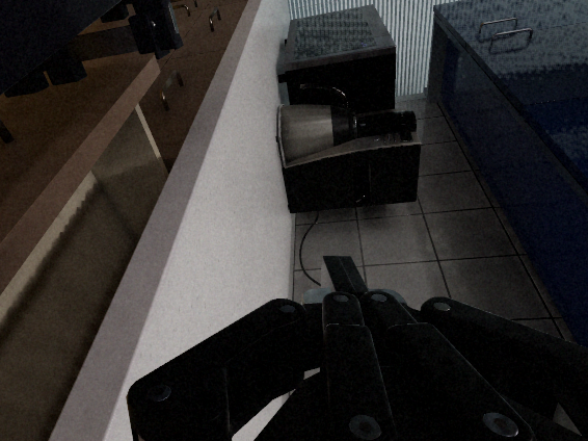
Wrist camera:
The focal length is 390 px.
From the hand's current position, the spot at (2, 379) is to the left.
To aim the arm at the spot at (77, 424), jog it 145 mm to the left and 111 mm down.
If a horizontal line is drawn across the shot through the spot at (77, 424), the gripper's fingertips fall above it.
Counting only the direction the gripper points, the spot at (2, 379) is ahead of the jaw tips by 130 mm.
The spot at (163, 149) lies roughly 443 mm from the fingertips.
